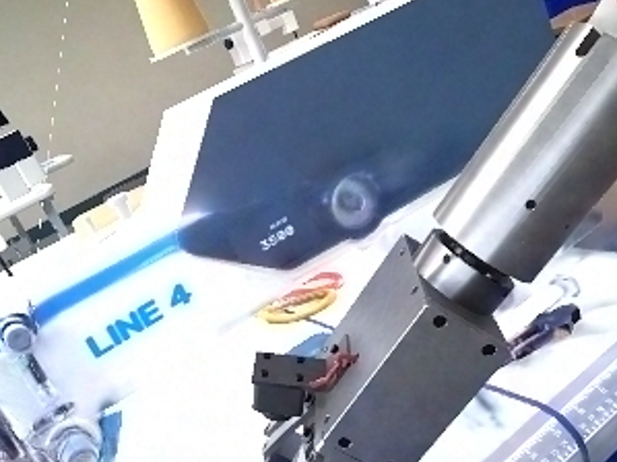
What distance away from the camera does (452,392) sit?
0.257 m

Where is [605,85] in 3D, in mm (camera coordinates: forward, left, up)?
(236, -102, 49)

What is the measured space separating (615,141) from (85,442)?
32.7 centimetres

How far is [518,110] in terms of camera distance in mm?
255

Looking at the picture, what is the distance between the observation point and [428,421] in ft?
0.857

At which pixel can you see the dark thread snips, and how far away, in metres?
(545,331), 0.513 metres

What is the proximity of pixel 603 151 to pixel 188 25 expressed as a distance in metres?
0.550

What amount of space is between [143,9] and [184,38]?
5.2 centimetres

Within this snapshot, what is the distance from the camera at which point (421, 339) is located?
0.817 ft

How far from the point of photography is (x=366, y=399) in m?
0.258

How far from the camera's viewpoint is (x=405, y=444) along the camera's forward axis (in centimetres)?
26.5

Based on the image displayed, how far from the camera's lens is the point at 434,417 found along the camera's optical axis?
0.260m

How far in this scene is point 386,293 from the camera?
292mm

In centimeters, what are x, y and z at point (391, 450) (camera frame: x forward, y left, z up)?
(26.6, -3.4, -9.2)
